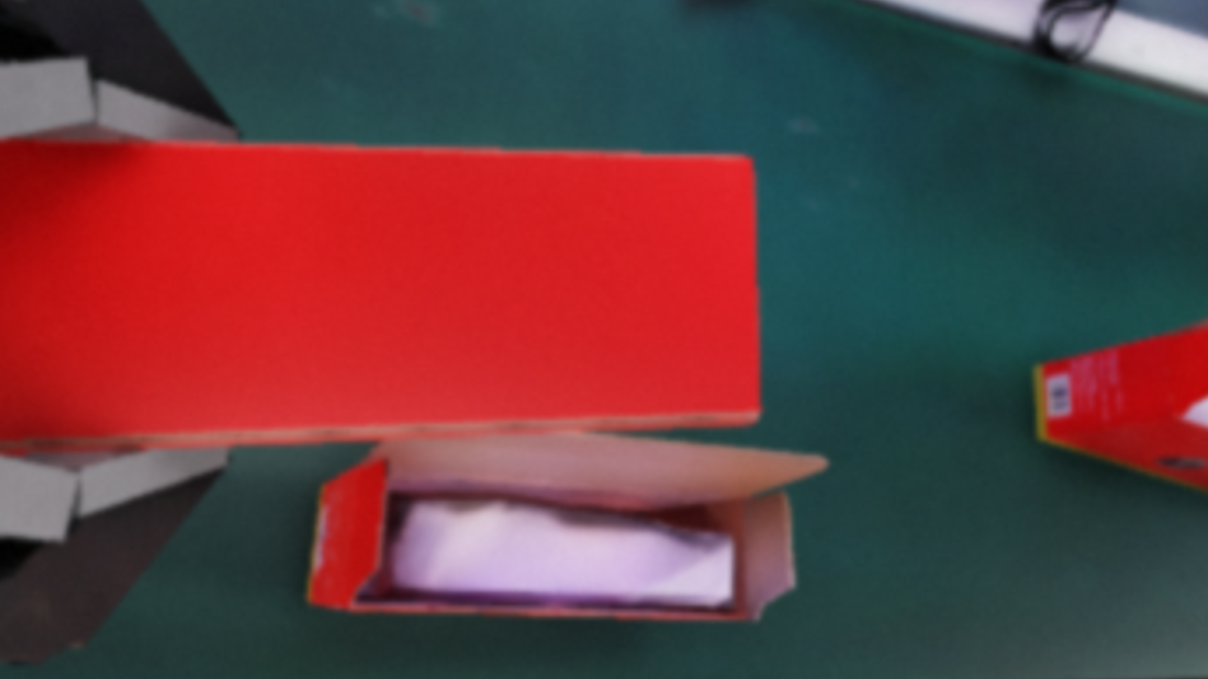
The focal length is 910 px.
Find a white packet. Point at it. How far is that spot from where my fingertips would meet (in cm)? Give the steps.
Where the fingertips would meet: pixel (163, 295), depth ≈ 15.6 cm
White packet: pixel (611, 568), depth ≈ 32.7 cm
Forward = object depth − fingertip depth = 32.7 − 15.6 = 17.1 cm
Right of the fingertips ≈ 8.6 cm
Down from the fingertips ≈ 11.4 cm
Distance = √(forward² + right² + down²) = √(17.1² + 8.6² + 11.4²) = 22.3 cm
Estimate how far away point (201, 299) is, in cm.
13.1
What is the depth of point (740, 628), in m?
0.415
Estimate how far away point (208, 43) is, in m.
0.415
